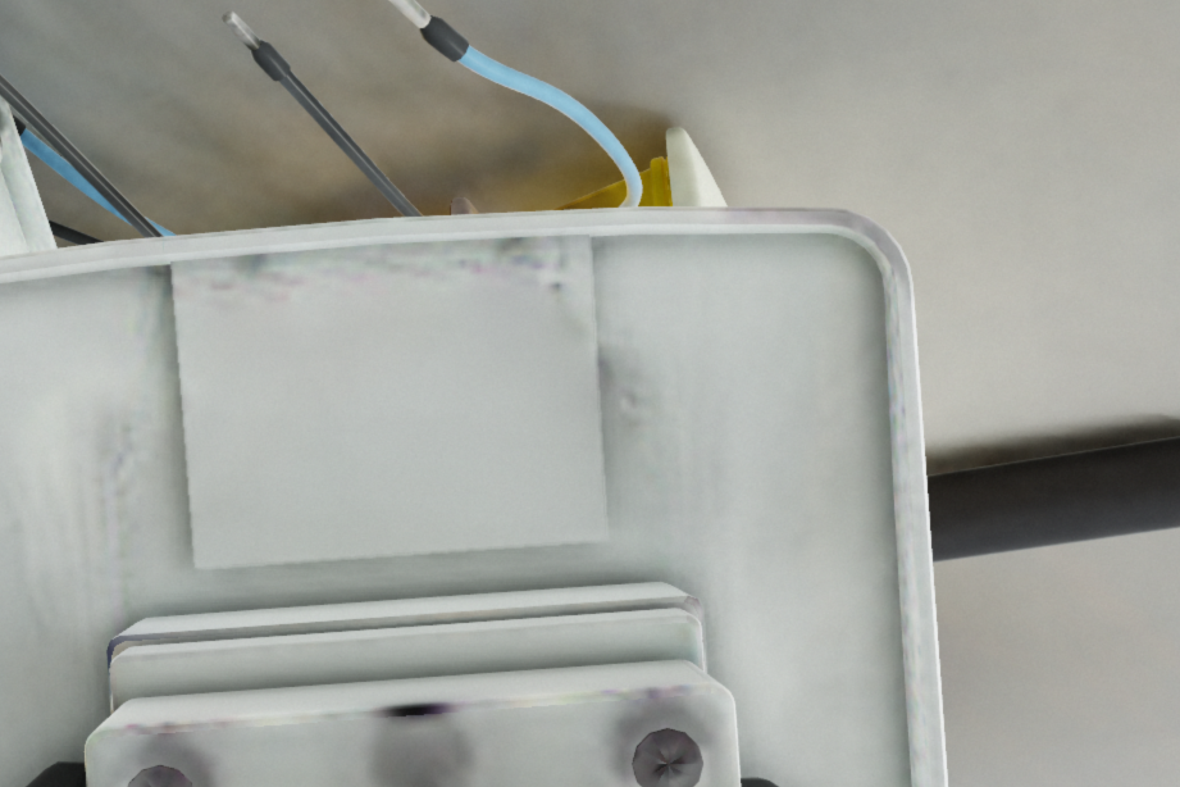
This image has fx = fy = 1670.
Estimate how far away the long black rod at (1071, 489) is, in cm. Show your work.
Actual span ≈ 2.8 cm
Edge pixels: (1066, 453), (1079, 542)
Span in the image = √((1079 − 1066)² + (542 − 453)²) = 90 px
Depth = focal length × actual span / span in the image = 1670 × 2.8 / 90 = 52.0 cm
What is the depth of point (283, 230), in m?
0.13
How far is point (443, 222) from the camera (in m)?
0.13
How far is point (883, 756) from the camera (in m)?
0.13
